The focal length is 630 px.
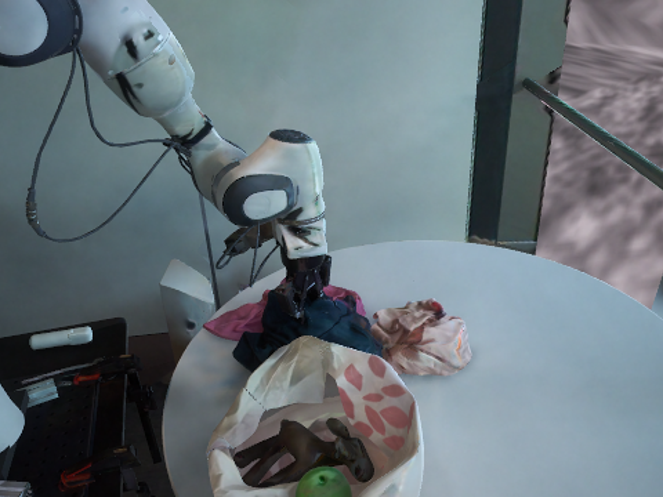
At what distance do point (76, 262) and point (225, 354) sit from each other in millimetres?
1306

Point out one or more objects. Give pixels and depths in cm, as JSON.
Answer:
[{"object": "white rounded cylinder", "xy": [69, 338], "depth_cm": 121.0}, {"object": "dark brown lumpy toy", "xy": [321, 452], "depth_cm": 93.3}]

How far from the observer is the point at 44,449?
38.92 inches

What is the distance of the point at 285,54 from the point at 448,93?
573mm

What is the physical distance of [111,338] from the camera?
1237mm

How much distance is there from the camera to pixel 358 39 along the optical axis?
203.6cm

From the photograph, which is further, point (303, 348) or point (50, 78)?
point (50, 78)

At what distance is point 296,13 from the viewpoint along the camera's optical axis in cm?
197.5

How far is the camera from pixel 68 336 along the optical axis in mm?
1210

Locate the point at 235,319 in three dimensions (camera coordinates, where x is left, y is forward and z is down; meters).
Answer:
(0.197, 1.310, 0.147)

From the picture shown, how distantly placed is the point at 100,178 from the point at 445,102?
1209 mm

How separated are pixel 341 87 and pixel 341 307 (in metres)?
1.140

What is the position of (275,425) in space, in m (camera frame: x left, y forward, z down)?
(0.093, 1.061, 0.298)

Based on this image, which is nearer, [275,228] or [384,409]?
[384,409]

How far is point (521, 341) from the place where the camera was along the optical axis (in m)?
1.226

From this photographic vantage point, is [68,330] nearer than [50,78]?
Yes

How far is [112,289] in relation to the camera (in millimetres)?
2390

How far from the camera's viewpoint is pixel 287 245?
0.991 meters
